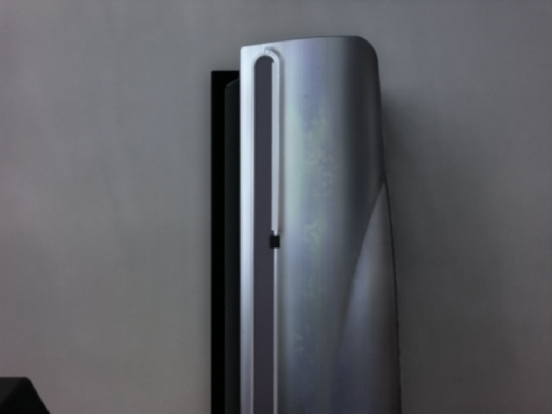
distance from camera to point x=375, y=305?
Close to 4.2 in.
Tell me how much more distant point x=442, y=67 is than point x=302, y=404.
That's about 2.0 in.
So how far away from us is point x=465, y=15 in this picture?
It's 6.3 in away.
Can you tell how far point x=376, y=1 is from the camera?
Maybe 6.2 in.
